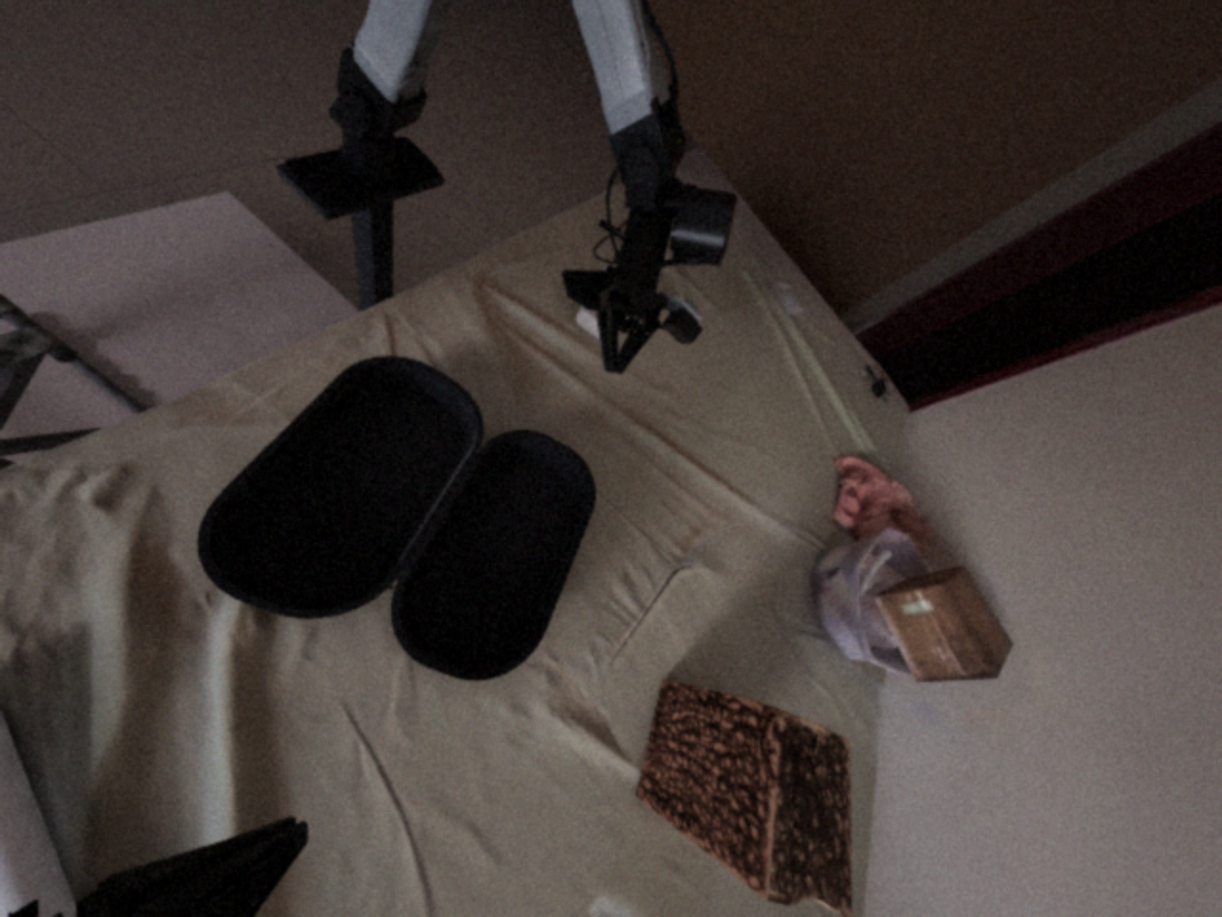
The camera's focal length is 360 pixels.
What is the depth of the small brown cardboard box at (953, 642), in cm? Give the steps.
Real span: about 20.5 cm
Edge pixels: (920, 575), (972, 680)
Apparent span = sqrt((972 - 920)^2 + (680 - 575)^2) = 117 px
Depth = focal length * real span / apparent span = 360 * 20.5 / 117 = 63.1 cm
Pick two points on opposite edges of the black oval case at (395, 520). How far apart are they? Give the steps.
Real span: about 27.5 cm
Edge pixels: (362, 605), (451, 378)
Apparent span = sqrt((451 - 362)^2 + (605 - 378)^2) = 244 px
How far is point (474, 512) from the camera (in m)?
0.477
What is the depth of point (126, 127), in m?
0.869
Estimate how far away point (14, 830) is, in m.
0.250
